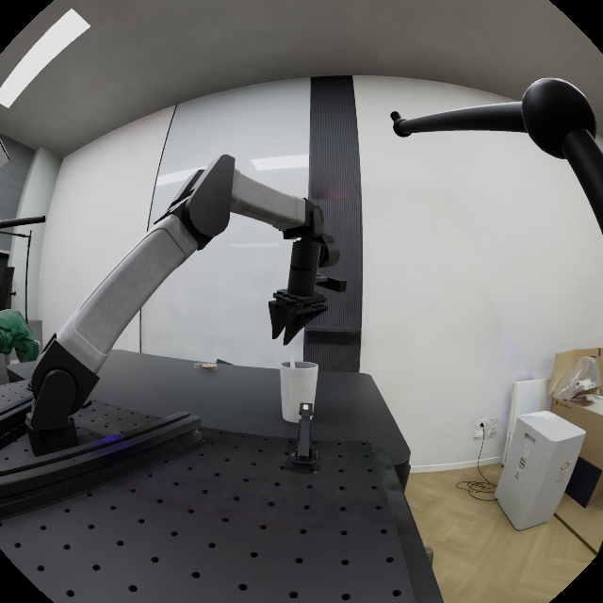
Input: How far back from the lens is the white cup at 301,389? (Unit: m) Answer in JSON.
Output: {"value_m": 0.55}
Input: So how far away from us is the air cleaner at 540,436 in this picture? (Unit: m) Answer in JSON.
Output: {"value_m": 0.71}
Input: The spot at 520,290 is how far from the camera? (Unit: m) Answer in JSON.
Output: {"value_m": 1.27}
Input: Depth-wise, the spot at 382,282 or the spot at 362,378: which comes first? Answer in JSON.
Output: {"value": "spot at 362,378"}
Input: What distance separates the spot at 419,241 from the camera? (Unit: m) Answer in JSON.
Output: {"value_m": 1.39}
